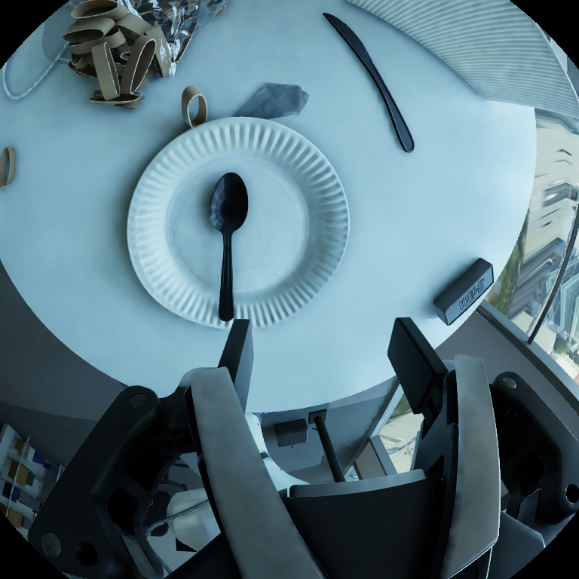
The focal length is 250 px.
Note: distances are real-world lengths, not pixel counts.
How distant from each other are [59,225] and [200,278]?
186mm

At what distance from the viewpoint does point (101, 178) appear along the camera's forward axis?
0.184m

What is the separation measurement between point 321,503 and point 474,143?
407 mm

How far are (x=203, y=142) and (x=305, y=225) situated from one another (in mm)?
132

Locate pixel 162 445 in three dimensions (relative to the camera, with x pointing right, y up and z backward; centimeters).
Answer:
(-3.8, -4.7, -5.8)

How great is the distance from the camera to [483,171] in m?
0.264

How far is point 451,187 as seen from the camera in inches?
10.56

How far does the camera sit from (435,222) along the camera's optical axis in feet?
0.949

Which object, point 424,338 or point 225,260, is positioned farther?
point 225,260

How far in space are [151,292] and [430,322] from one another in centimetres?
41.9

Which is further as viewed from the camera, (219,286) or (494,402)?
(219,286)

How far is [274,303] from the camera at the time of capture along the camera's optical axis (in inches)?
11.07

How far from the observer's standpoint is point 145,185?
0.188 meters

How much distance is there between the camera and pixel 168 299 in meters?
0.244

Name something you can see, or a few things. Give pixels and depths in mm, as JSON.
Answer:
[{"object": "black eraser block", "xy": [459, 289], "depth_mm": 332}, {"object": "rubber band", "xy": [198, 120], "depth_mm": 182}, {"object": "black knife", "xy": [375, 74], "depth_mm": 183}, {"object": "black spoon", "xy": [231, 185], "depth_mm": 215}]

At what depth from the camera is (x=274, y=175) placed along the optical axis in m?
0.225

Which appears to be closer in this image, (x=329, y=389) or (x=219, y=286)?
(x=219, y=286)

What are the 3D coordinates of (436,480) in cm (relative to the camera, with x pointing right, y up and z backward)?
(3.2, -4.2, -3.7)
